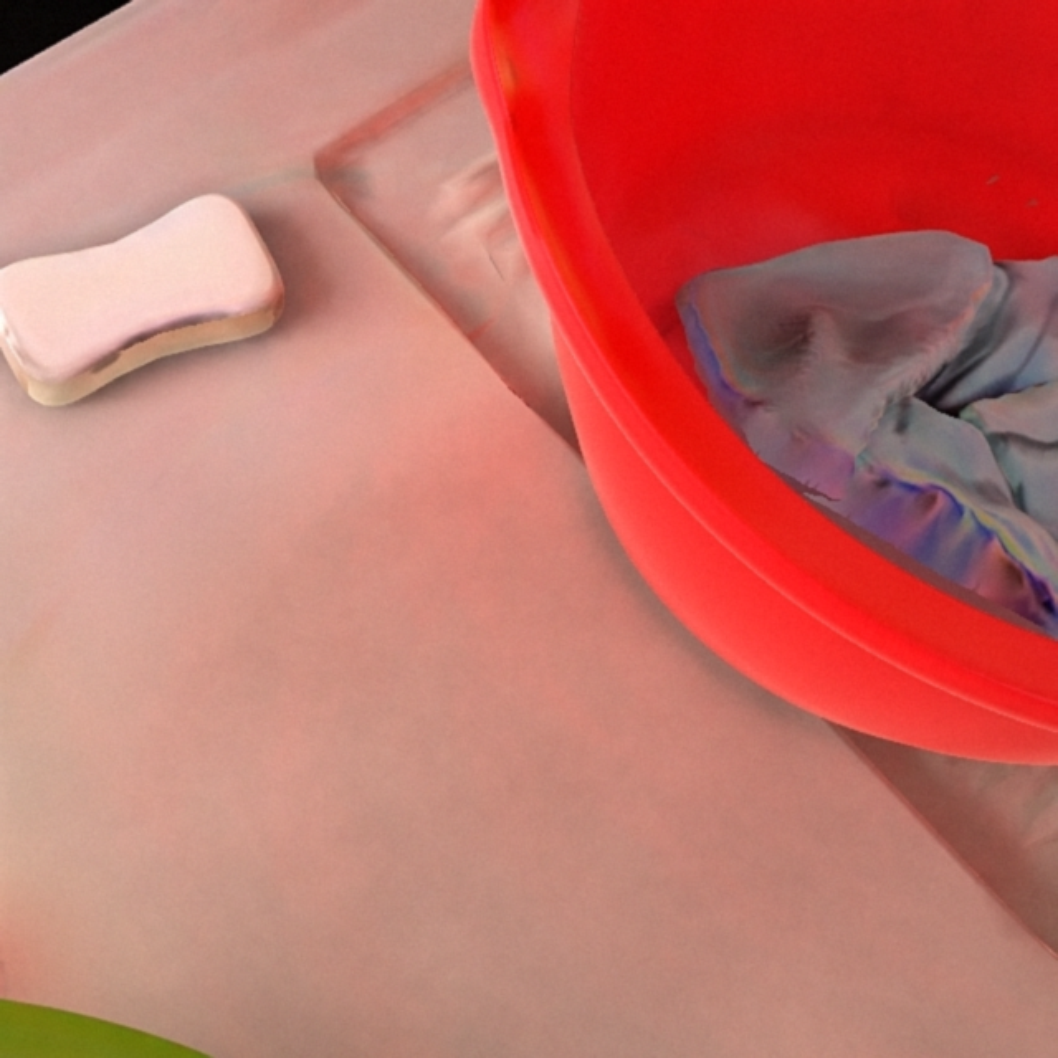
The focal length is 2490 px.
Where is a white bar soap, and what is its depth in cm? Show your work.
Location: (182, 273)
Edge pixels: (114, 241), (157, 358)
Span in pixels = sqrt((157 - 114)^2 + (358 - 241)^2) = 125 px
Actual span: about 4.1 cm
Depth = focal length * actual span / span in pixels = 2490 * 4.1 / 125 = 81.7 cm
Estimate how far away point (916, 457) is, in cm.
76.5
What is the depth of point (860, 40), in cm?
87.0
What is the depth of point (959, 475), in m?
0.765
